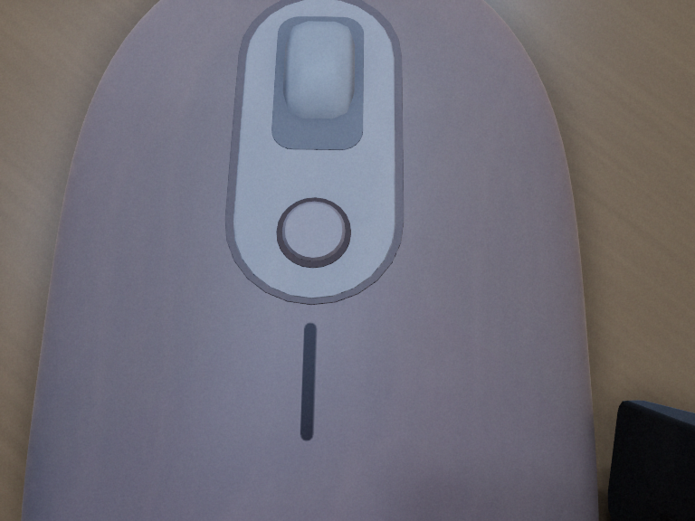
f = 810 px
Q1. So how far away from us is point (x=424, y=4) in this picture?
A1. 4 inches

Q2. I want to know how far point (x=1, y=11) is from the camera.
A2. 5 inches

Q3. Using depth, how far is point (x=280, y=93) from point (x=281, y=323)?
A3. 1 inch

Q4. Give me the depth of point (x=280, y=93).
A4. 4 inches

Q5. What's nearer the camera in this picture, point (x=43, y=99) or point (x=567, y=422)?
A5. point (x=567, y=422)

